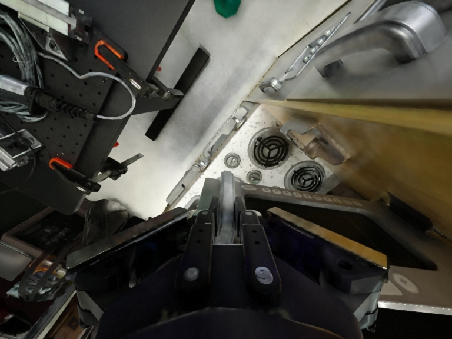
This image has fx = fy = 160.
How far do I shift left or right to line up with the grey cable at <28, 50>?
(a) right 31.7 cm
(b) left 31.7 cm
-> b
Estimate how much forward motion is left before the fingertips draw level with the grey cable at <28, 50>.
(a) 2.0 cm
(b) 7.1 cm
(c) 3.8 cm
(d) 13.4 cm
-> d
